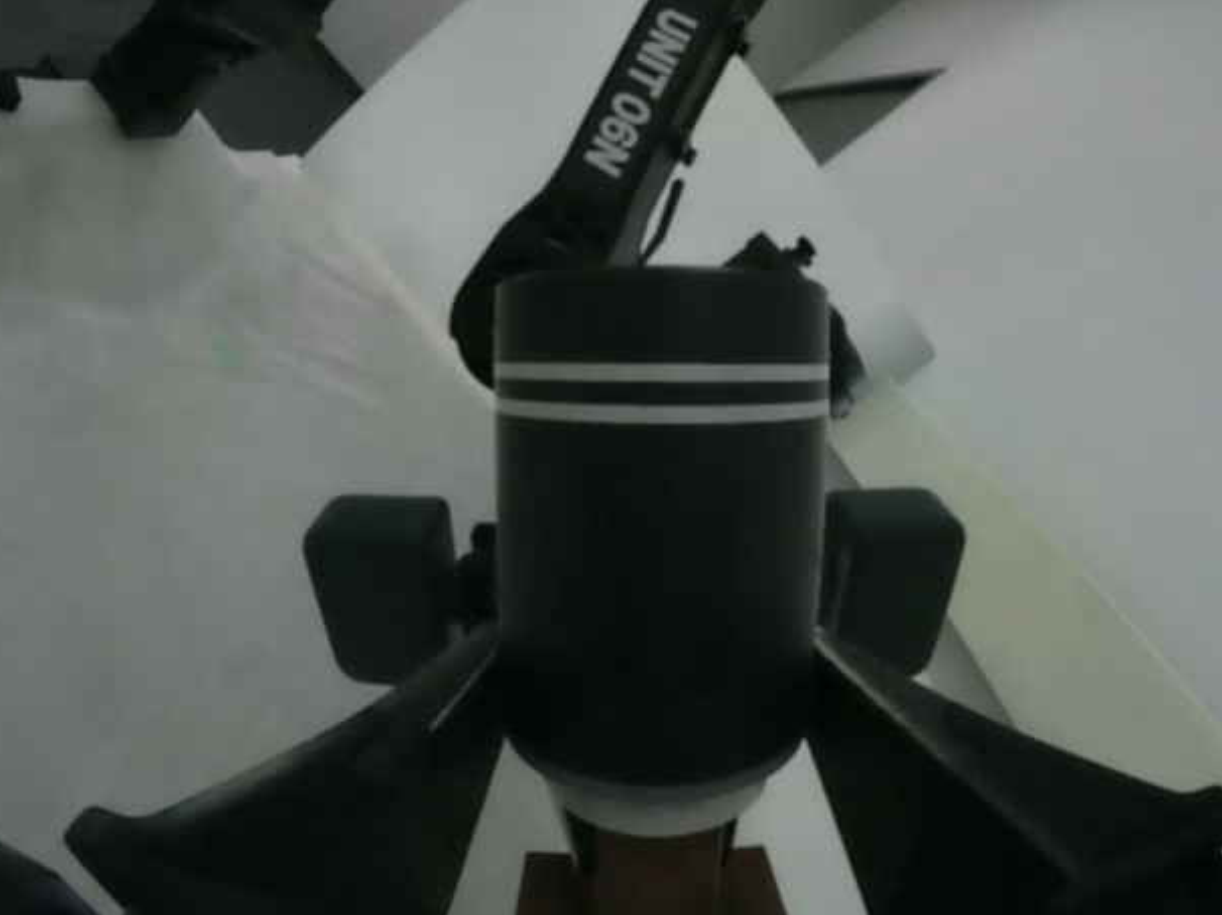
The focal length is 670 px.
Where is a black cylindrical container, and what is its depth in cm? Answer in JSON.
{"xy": [686, 649], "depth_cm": 8.0}
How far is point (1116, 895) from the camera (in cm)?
3.8
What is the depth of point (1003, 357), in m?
0.80
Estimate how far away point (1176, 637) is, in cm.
37.6
